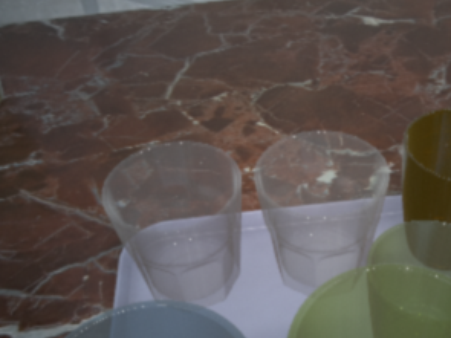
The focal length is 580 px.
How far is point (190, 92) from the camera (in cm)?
59.2
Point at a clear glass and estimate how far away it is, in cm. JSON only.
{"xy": [304, 173], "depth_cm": 40.3}
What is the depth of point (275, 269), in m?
0.417
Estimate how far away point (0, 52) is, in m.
0.652
